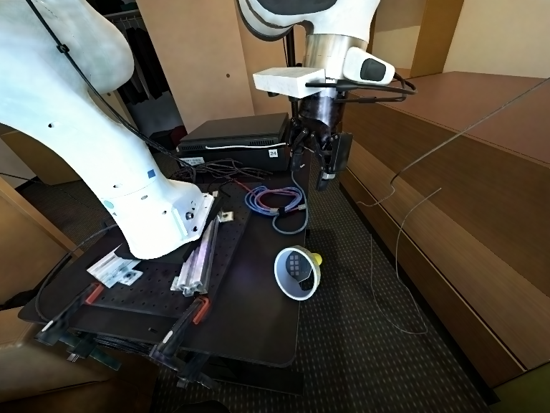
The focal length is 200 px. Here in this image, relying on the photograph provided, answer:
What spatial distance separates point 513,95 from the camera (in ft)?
2.738

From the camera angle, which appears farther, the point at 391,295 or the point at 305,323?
the point at 391,295

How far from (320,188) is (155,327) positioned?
0.392 meters

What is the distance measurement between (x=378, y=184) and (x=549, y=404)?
904 mm

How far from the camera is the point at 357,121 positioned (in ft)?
4.148

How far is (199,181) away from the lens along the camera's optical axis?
31.51 inches

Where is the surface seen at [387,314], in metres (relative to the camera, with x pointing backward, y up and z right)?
(-0.977, -0.520, 0.545)

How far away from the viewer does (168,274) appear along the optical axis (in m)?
0.445

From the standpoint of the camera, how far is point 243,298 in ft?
1.284

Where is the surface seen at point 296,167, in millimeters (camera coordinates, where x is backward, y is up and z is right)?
(-429, 83, 46)

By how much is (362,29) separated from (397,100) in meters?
0.111

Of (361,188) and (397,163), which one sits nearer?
(397,163)

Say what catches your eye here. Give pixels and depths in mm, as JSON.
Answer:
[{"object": "yellow handled ring", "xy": [287, 274], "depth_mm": 390}, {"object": "cable", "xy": [43, 317], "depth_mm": 405}, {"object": "black computer", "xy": [245, 135], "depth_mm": 726}]

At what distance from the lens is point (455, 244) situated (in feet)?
2.334

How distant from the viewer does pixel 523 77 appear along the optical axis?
39.76 inches

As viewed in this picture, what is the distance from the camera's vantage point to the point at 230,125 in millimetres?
845

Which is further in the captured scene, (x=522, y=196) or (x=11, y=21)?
(x=522, y=196)

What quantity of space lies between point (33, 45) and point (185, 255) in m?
0.337
